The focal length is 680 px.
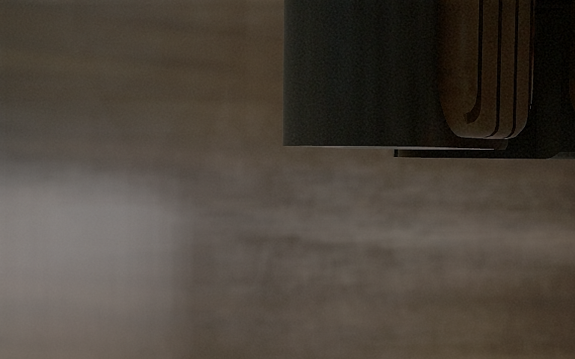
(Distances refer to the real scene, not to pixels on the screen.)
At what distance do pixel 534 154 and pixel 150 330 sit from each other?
7.4 centimetres

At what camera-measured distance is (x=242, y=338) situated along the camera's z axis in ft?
0.392

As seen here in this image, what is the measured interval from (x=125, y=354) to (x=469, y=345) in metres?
0.063

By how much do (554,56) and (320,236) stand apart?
0.064m

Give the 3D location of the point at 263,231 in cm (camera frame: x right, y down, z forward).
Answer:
(-0.4, 0.9, 11.9)

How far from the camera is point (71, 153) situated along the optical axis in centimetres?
11.3

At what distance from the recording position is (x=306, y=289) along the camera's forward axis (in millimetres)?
121

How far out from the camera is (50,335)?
0.371 feet

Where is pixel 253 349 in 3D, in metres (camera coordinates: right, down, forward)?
(-0.006, 0.030, 0.120)

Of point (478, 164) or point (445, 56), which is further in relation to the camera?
point (478, 164)

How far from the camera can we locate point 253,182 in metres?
0.119

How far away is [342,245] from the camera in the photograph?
4.81 inches

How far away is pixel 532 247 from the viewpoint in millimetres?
129

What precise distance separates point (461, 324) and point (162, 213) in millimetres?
59

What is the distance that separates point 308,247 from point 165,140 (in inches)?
1.23

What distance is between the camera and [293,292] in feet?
0.396

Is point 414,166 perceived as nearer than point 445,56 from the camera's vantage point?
No

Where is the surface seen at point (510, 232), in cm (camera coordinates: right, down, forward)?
(4.2, 1.0, 12.8)

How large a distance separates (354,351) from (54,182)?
60 millimetres

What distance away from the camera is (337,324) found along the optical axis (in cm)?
12.3

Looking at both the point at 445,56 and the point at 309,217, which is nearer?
the point at 445,56
